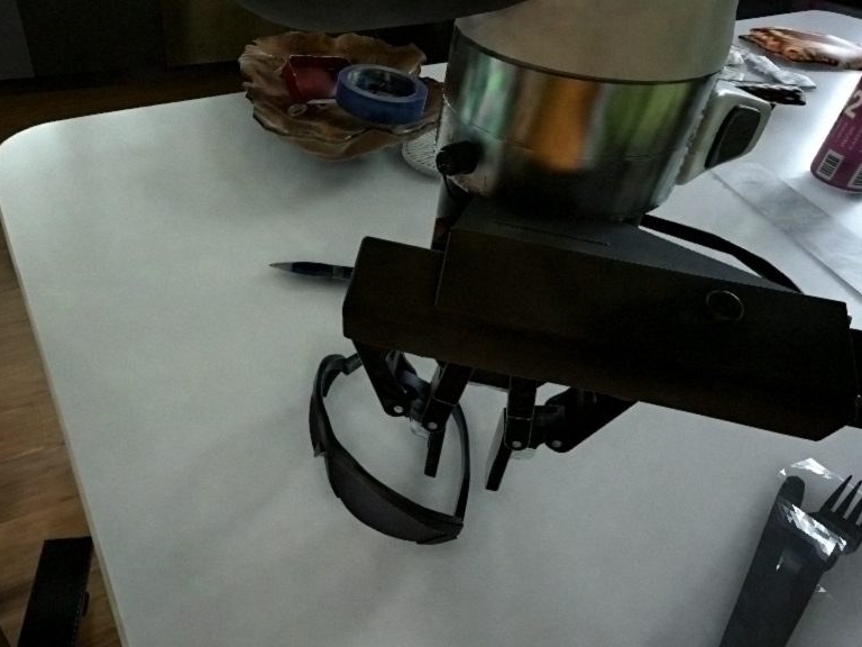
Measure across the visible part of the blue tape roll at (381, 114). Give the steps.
Physical span ≈ 9.4 cm
Edges: (336, 85), (425, 103)
Span in the image = √((425 - 336)² + (103 - 85)²) = 91 px
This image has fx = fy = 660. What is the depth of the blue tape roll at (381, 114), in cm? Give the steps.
Depth = focal length · physical span / span in the image = 660 · 9.4 / 91 = 68.2 cm
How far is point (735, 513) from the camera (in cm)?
38.2
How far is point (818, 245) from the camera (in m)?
0.607
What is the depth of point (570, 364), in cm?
18.1
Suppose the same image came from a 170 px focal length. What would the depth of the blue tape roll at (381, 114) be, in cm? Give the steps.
Depth = focal length · physical span / span in the image = 170 · 9.4 / 91 = 17.6 cm
